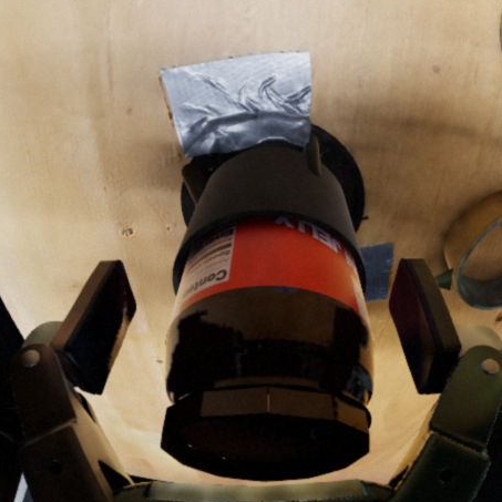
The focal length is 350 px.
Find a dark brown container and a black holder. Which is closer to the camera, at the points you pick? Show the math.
Dark brown container: pixel (255, 314), depth ≈ 8.7 cm
Black holder: pixel (241, 170), depth ≈ 15.0 cm
Compare the depths: 8.7 < 15.0
Closer: dark brown container
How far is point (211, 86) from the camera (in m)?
0.159
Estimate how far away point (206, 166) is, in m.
0.176
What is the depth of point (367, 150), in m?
0.177
